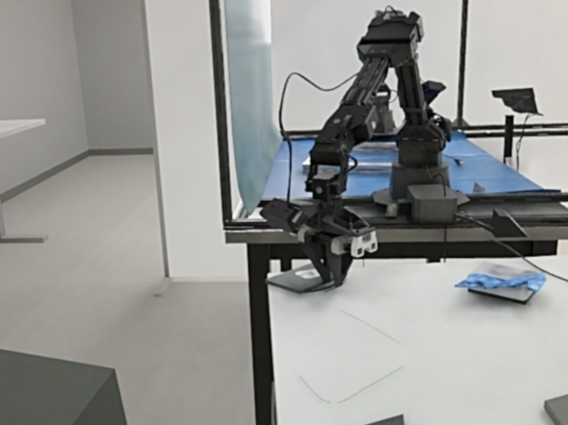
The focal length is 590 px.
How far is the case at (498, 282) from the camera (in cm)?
86.5
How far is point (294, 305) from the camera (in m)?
0.914
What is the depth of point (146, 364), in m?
2.127
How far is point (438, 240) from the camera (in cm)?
120.1
